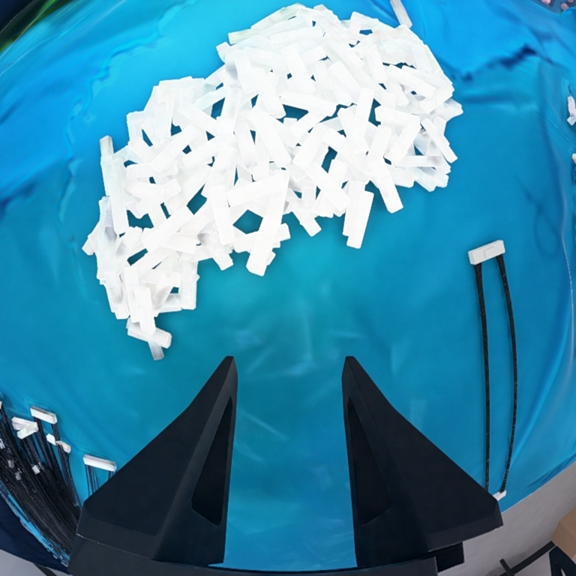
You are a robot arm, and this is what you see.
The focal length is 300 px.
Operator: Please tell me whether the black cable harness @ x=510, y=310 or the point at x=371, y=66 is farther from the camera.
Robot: the black cable harness @ x=510, y=310
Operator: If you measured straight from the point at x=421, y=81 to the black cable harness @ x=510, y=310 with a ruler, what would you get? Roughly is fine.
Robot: around 16 cm
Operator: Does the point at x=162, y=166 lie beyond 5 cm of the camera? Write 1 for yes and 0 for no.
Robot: 1
